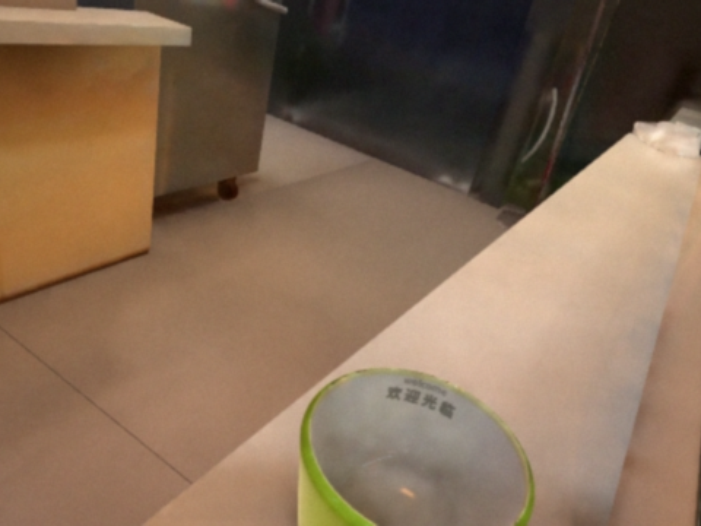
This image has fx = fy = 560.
[request] Which of these two is further from the camera: the surface at (542, 219), the surface at (94, 306)?
A. the surface at (542, 219) B. the surface at (94, 306)
[reply] B
[request] Which of these two is further from the camera: the surface at (35, 494), the surface at (663, 475)?
A. the surface at (663, 475) B. the surface at (35, 494)
[reply] B
[request] Which of these two is further from the camera: the surface at (110, 142), the surface at (8, 152)?
A. the surface at (110, 142) B. the surface at (8, 152)
[reply] A
[request] depth of the surface at (633, 525)
A. 13.5 cm B. 38.7 cm C. 27.2 cm D. 19.2 cm
[reply] C
[request] How far off is the surface at (663, 475) from the surface at (110, 142)?
A. 34.8 cm B. 370.5 cm C. 168.4 cm D. 76.6 cm
[reply] C
